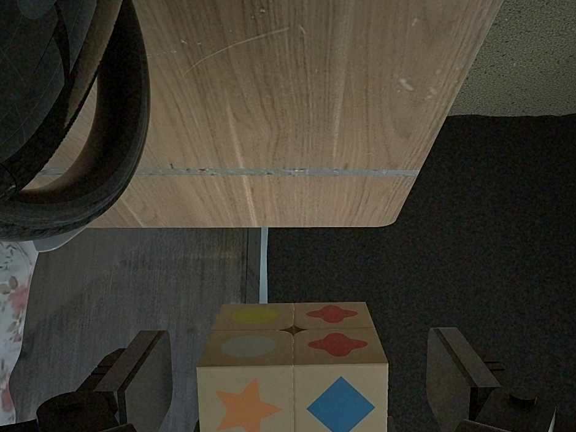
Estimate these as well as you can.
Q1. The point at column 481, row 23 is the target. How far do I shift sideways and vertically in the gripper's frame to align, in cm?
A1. 13.8 cm to the right, then 13.7 cm up

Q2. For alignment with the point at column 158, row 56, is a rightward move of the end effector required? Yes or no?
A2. no

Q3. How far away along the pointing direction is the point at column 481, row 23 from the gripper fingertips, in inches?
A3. 11.6 in

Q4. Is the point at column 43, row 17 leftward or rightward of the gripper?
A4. left

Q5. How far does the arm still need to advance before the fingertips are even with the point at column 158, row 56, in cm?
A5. 33.2 cm

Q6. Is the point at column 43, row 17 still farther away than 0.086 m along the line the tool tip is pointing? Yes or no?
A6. no

